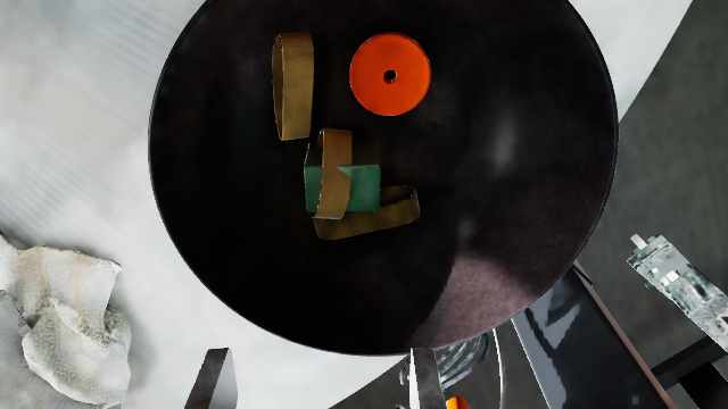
distance camera to the brown band located at (328,206): 21.3 cm
pixel (601,303) depth from viewpoint: 46.0 cm
depth at the green block located at (363,164): 21.1 cm
